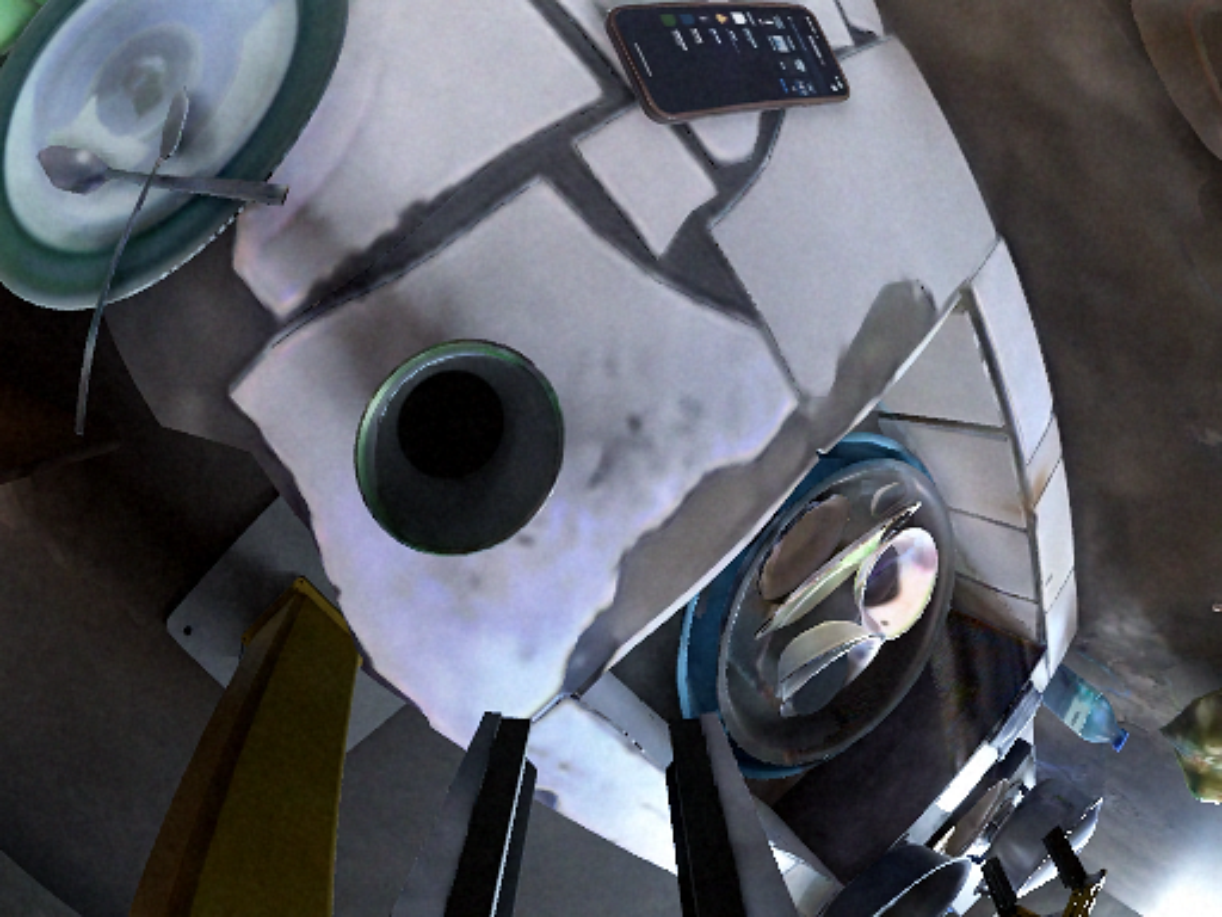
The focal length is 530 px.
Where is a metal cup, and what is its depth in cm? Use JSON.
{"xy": [471, 474], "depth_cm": 24.7}
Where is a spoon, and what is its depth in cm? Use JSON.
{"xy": [170, 144], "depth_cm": 16.4}
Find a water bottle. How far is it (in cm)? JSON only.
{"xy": [1058, 696], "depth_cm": 59.4}
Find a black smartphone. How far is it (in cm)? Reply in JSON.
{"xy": [669, 70], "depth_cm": 24.6}
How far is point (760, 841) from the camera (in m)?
0.08
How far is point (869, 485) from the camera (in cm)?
58.1
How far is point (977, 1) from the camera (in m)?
0.23
